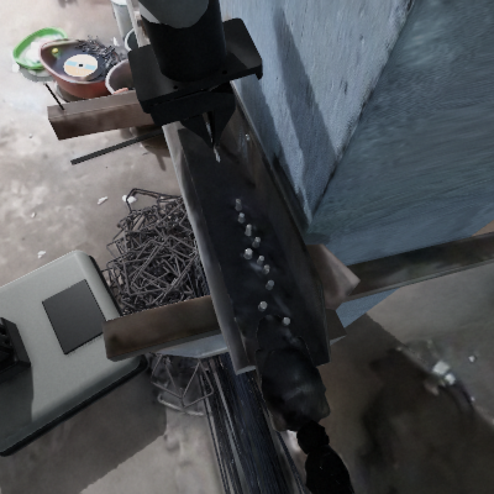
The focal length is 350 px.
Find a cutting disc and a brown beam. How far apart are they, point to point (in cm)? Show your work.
Cutting disc: pixel (73, 59), depth ≈ 175.4 cm
Brown beam: pixel (418, 272), depth ≈ 50.1 cm
Offset across the image ≈ 145.1 cm
Depth offset = 175.4 - 50.1 = 125.3 cm
Distance = √(offset across the image² + depth offset²) = √(145.1² + 125.3²) = 191.7 cm
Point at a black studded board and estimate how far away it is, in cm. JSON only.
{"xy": [293, 310], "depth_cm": 31.1}
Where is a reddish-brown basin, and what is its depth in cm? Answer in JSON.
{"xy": [98, 85], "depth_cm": 169.6}
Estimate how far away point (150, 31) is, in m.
0.24
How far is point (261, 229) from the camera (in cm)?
35.1
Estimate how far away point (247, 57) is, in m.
0.27
